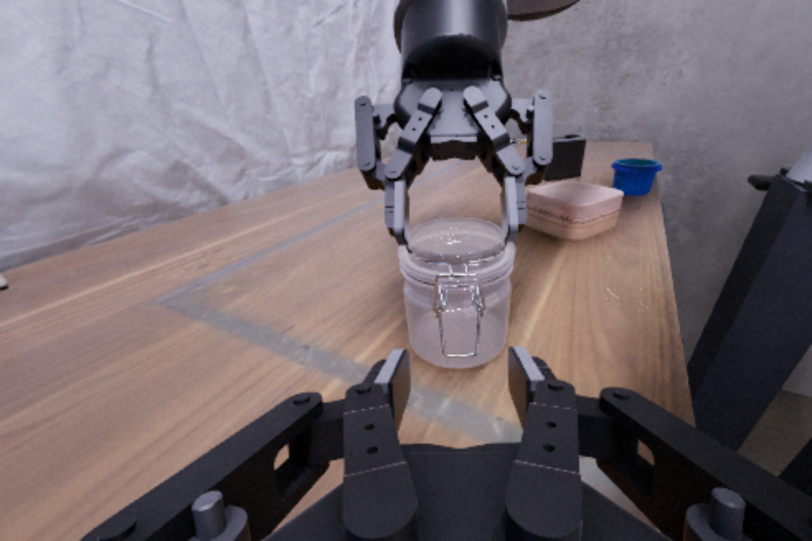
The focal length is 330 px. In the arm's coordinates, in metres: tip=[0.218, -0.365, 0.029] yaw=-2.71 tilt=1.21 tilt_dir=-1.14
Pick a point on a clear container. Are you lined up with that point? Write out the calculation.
Clear container: at (469, 263)
Where the gripper would land if it went straight down: (460, 456)
Gap right in the picture ≈ 0.008 m
Gap up in the picture ≈ 0.069 m
Picture right, in the arm's axes = (cos(yaw), sin(yaw)) = (cos(-2.71), sin(-2.71)) = (-0.908, -0.418)
Picture up, in the arm's axes = (-sin(yaw), cos(yaw)) = (0.418, -0.908)
Move = gap right * picture right + gap up * picture up = 0.008 * (-0.908, -0.418) + 0.069 * (0.418, -0.908) = (0.022, -0.066) m
Target = tip + move = (0.218, -0.365) + (0.022, -0.066) = (0.240, -0.431) m
Length of the move = sqrt(0.022^2 + (-0.066)^2) = 0.070 m
Lined up (within 0.02 m)? 0.070 >= 0.02, so no
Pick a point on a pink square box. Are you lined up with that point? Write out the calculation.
Pink square box: at (561, 200)
Where the gripper would land if it went straight down: (460, 456)
Gap right in the picture ≈ 0.134 m
Gap up in the picture ≈ 0.307 m
Picture right, in the arm's axes = (cos(yaw), sin(yaw)) = (cos(-2.71), sin(-2.71)) = (-0.908, -0.418)
Picture up, in the arm's axes = (-sin(yaw), cos(yaw)) = (0.418, -0.908)
Move = gap right * picture right + gap up * picture up = 0.134 * (-0.908, -0.418) + 0.307 * (0.418, -0.908) = (0.007, -0.335) m
Target = tip + move = (0.218, -0.365) + (0.007, -0.335) = (0.225, -0.700) m
Length of the move = sqrt(0.007^2 + (-0.335)^2) = 0.335 m
Lined up (within 0.02 m)? 0.335 >= 0.02, so no
